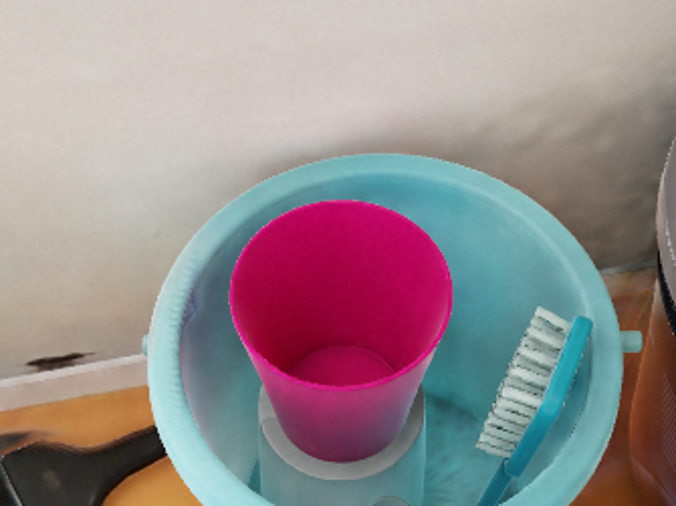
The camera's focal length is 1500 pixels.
closer to camera (the teal brush at pixel (547, 365) vs the spot at (674, 502)):
the teal brush at pixel (547, 365)
the spot at (283, 390) camera range:
60 centimetres
range the teal brush at pixel (547, 365) to the pink cup at pixel (346, 365):
13 centimetres
the pink cup at pixel (346, 365) camera range:
69 centimetres
